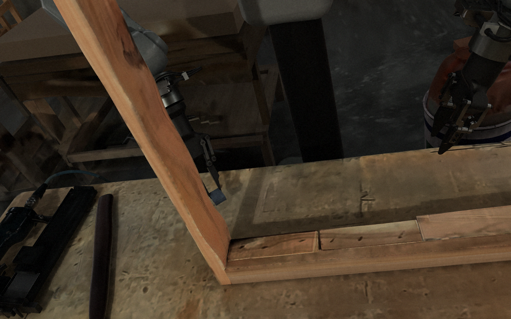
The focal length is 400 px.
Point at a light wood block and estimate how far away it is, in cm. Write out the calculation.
Pixel: (403, 228)
Opposite edges: (320, 240), (419, 230)
Span in pixels = √((419 − 320)² + (240 − 230)²) = 100 px
Real span ≈ 15.8 cm
Distance from the camera = focal length × real span / span in pixels = 400 × 15.8 / 100 = 63.2 cm
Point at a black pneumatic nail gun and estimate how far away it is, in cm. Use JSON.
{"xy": [44, 259], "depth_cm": 85.6}
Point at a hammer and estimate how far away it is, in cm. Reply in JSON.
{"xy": [101, 250], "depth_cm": 84.0}
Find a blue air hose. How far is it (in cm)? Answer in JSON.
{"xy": [95, 174], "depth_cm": 117.8}
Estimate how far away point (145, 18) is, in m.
1.611
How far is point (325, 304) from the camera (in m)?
0.647
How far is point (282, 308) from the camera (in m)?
0.662
